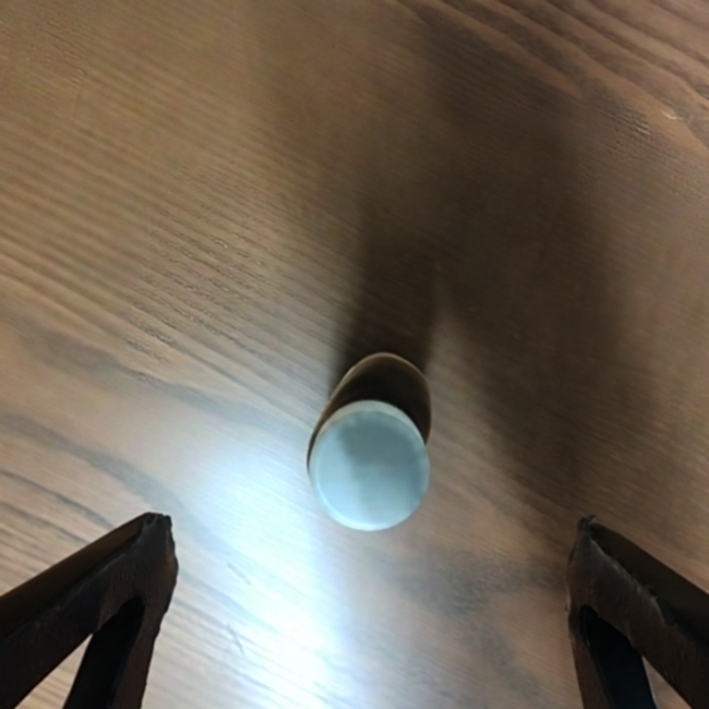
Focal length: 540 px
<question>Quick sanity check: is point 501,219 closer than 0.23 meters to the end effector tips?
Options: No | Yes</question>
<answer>Yes</answer>
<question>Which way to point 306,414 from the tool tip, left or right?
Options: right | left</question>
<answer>left</answer>
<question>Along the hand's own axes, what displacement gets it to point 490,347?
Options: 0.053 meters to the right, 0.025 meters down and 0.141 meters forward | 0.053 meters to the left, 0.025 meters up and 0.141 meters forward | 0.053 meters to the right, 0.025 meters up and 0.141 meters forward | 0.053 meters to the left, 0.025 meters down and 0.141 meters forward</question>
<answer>0.053 meters to the right, 0.025 meters down and 0.141 meters forward</answer>
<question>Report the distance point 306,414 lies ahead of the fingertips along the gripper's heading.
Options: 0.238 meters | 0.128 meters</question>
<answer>0.128 meters</answer>
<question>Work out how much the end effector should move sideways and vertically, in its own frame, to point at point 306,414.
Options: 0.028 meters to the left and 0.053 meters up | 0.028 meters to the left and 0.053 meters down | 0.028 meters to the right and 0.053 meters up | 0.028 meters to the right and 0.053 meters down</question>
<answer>0.028 meters to the left and 0.053 meters down</answer>
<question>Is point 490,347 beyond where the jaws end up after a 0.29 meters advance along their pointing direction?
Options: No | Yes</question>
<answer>No</answer>
